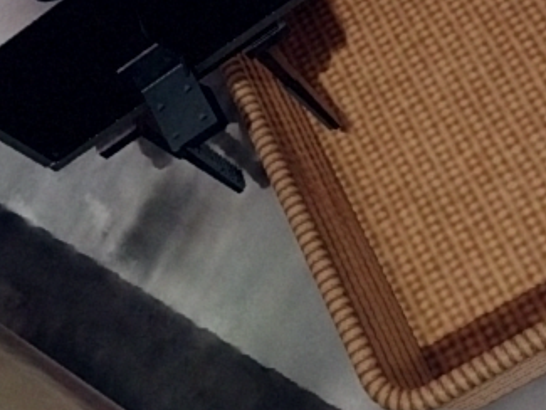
1. Which lies at a shorter distance from the camera: pixel (x=36, y=14) or pixel (x=63, y=299)?
pixel (x=36, y=14)
2. How long would a straight line from pixel (x=254, y=346) to the brown woven basket located at (x=472, y=226) be?
16.4cm
3. Kindly provide the distance between pixel (x=299, y=220) and pixel (x=462, y=126).
16.2cm
4. Looking at this photo, what's the depth of pixel (x=299, y=220)?
50.7cm
5. Is the gap between the camera and the brown woven basket located at (x=472, y=226) smaller than 40cm? Answer yes or no.
no
6. Looking at this photo, what's the depth of pixel (x=108, y=170)?
72.4cm
